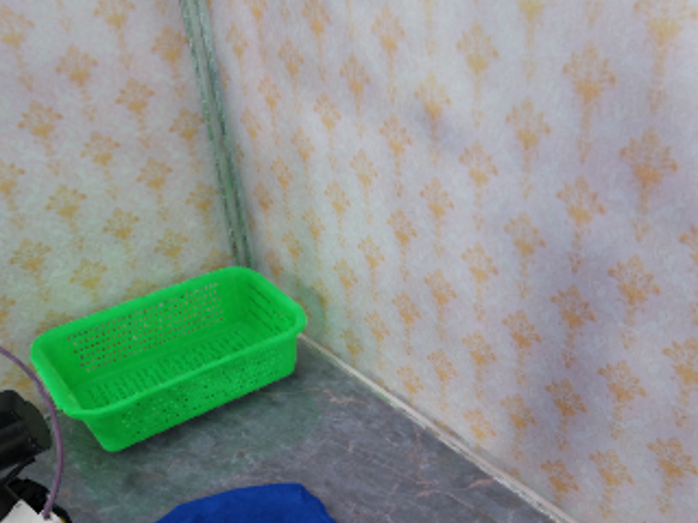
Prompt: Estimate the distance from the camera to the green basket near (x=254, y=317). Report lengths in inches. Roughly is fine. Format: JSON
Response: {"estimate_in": 53}

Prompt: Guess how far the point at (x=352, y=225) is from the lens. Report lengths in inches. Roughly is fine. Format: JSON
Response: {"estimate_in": 44}

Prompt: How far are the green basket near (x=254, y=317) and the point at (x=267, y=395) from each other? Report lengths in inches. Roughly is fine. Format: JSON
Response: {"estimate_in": 7}

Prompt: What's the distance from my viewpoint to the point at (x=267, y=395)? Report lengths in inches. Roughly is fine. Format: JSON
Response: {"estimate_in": 48}

